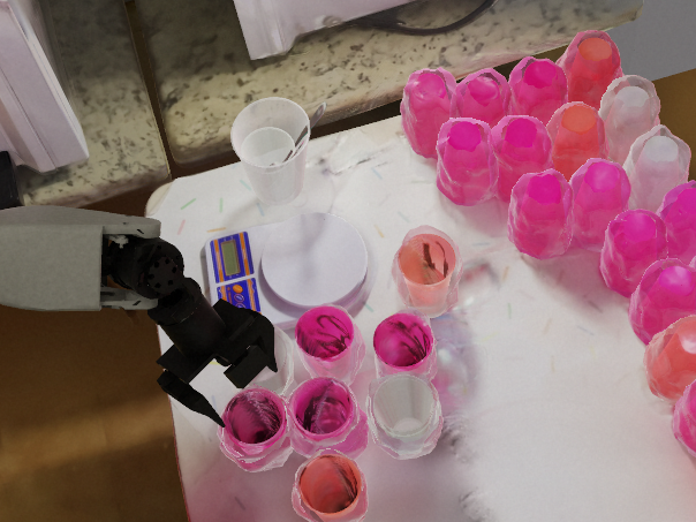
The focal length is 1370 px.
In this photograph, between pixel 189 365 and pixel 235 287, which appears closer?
pixel 189 365

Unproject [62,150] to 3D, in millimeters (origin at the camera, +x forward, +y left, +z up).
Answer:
(1893, 394, 153)

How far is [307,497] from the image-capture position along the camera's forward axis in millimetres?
1649

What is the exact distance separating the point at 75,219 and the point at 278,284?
476 mm

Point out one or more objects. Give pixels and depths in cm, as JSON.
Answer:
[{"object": "pink drizzled cup", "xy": [319, 403], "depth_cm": 171.9}, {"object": "orange wrapped cup", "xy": [433, 256], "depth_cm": 179.4}, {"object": "clear utensil cup", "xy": [254, 143], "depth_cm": 188.1}]

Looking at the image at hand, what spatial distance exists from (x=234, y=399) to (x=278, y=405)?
54mm

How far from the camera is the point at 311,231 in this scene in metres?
1.862

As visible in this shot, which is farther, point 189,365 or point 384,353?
point 384,353

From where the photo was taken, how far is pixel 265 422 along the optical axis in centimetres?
173.9

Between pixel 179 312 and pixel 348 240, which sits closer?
pixel 179 312

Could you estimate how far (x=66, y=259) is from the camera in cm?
138.1

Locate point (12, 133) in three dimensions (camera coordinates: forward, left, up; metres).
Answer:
(1.845, 0.452, 0.172)

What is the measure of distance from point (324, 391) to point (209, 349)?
0.258 m

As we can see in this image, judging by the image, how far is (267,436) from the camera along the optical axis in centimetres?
176.0

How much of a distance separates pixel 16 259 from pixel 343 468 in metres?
0.502

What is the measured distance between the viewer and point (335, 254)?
1.845m

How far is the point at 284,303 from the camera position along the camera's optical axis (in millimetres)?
1836

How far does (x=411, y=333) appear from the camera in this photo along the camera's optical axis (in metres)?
1.748
